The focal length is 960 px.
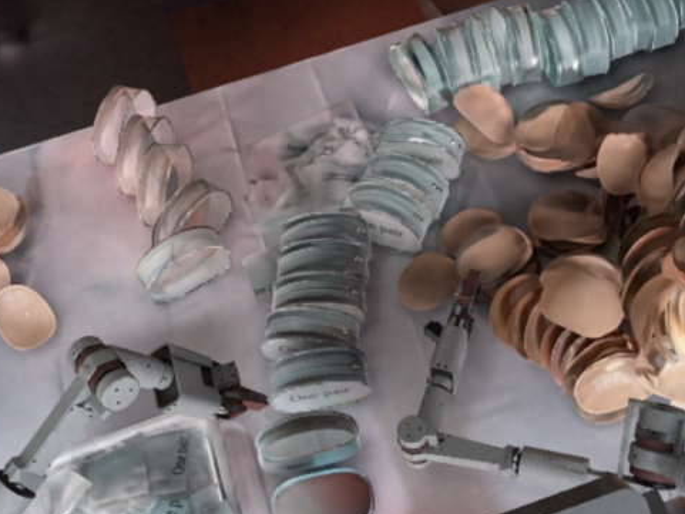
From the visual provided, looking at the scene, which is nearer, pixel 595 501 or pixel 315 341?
pixel 595 501

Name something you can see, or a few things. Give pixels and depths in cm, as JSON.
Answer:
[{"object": "clear greenish disc", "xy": [614, 17], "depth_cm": 182.4}, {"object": "clear case", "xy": [336, 500], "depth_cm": 154.1}]

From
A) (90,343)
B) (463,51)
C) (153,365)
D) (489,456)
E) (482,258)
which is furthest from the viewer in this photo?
(463,51)

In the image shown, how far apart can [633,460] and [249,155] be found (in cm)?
94.9

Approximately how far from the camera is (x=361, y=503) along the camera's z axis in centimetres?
153.4

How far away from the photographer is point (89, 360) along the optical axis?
1112 millimetres

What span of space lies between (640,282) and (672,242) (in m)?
0.085

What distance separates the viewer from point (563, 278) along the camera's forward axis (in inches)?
61.03

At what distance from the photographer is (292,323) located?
5.202ft

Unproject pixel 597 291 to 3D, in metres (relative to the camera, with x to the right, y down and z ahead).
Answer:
(0.406, 0.054, 1.516)

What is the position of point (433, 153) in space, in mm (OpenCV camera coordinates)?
(166, -189, 1742)

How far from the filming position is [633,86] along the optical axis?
1.852 m

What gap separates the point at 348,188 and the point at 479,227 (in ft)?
0.809

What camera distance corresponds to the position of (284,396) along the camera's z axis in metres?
1.554

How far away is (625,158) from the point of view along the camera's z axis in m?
1.631

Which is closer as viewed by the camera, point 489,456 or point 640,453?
point 640,453

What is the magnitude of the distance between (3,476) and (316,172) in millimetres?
887

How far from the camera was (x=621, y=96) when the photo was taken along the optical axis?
185.3 cm
